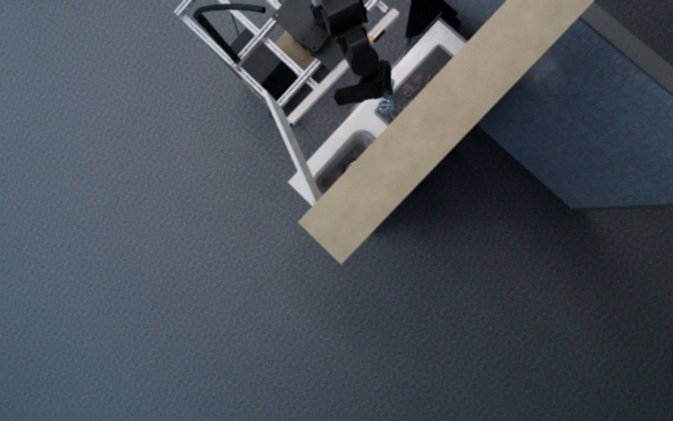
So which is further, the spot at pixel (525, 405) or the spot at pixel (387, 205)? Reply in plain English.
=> Of the spot at pixel (525, 405) and the spot at pixel (387, 205), the more distant from the viewpoint is the spot at pixel (525, 405).
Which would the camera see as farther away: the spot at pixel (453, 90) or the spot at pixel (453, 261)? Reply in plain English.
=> Of the spot at pixel (453, 90) and the spot at pixel (453, 261), the camera is farther from the spot at pixel (453, 261).
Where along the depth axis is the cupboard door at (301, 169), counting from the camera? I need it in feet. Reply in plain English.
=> The cupboard door at (301, 169) lies at roughly 2.3 feet from the camera.
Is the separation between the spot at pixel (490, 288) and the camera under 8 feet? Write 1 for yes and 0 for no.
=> 1
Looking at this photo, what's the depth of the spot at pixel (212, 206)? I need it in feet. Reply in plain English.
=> The distance between the lens and the spot at pixel (212, 206) is 6.0 feet.
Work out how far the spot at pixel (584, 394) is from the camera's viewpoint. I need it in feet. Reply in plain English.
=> The distance from the camera to the spot at pixel (584, 394) comes out to 5.3 feet.
